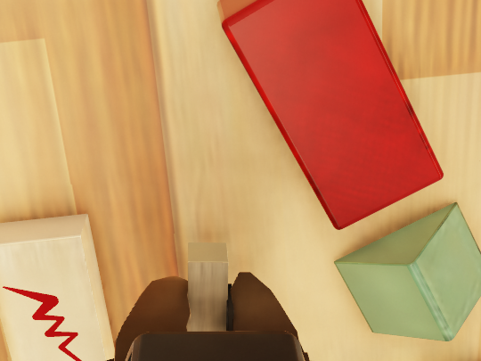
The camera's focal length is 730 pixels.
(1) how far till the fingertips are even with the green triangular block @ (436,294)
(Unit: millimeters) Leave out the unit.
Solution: 10
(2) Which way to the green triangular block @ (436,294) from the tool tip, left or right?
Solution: right
